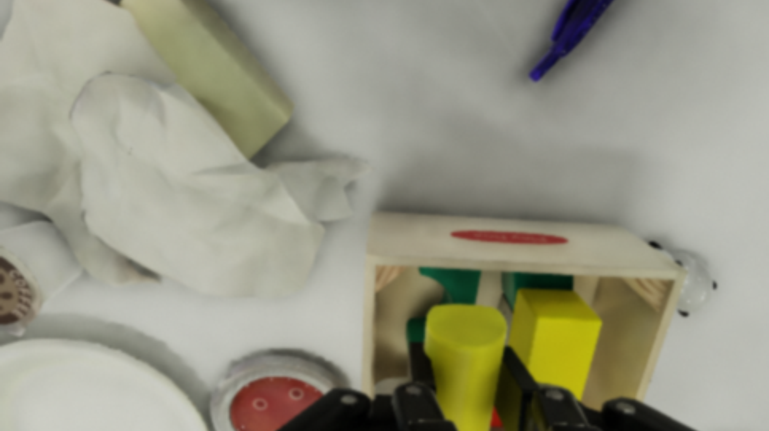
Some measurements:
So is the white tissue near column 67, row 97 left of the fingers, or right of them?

Left.

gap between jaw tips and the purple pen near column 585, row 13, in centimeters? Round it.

Approximately 16 centimeters.

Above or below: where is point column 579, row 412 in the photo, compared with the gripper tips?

Below.

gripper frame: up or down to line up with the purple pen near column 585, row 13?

Up.

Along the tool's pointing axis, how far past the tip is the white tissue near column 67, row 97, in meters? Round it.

Approximately 0.05 meters.

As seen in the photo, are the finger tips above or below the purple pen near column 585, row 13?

Below.

